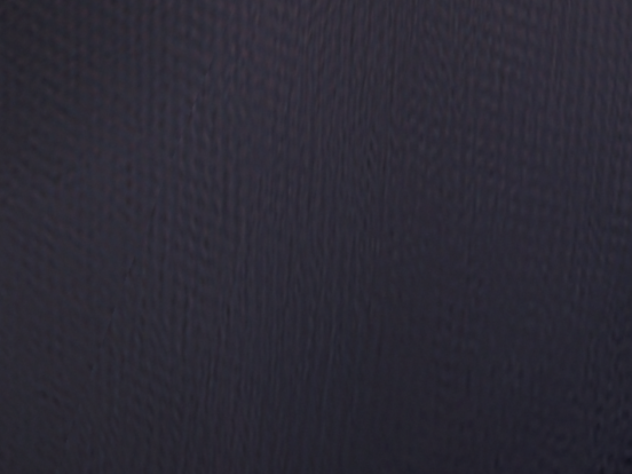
estimated depth of the spot at [429, 385]	180 mm.
distance from camera to the spot at [18, 420]	192 mm.
the spot at [278, 176] camera distance	181 mm.
